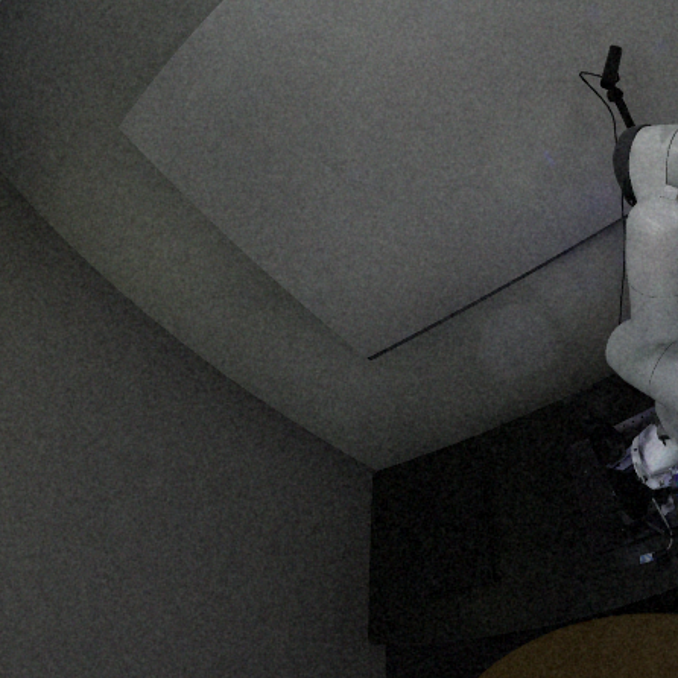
Along the camera's viewing axis, the spot at (345, 125) is 108 cm out.
Along the camera's viewing axis, the spot at (465, 464) is 126 cm out.
Along the camera's viewing axis, the spot at (476, 569) is 101 cm out.
Along the camera's viewing axis, the spot at (329, 78) is 99 cm out.
